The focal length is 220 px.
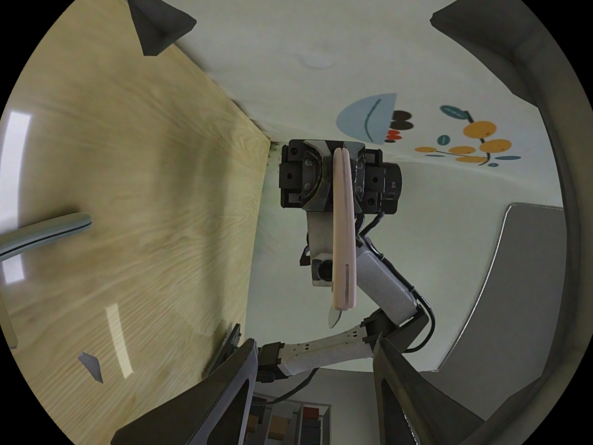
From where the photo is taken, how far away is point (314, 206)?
177 mm

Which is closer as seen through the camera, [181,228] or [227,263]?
[181,228]

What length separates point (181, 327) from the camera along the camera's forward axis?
259 mm

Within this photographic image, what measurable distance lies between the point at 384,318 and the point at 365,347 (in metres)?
0.069

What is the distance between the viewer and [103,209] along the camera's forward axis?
0.381ft

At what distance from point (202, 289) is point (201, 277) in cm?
2.5

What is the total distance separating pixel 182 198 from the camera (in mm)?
228

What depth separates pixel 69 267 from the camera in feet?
0.284

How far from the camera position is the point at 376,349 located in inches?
3.35

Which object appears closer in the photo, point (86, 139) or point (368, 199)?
point (86, 139)

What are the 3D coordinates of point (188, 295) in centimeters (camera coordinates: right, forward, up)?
(-15.7, 27.7, -10.6)

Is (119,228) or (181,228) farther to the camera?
(181,228)

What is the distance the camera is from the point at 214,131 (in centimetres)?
26.5

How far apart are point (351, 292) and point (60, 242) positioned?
0.170 m

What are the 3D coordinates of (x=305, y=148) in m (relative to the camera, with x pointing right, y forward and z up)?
(0.008, 0.184, 0.065)

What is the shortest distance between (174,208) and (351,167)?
0.643 ft

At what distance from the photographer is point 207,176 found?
0.912 ft
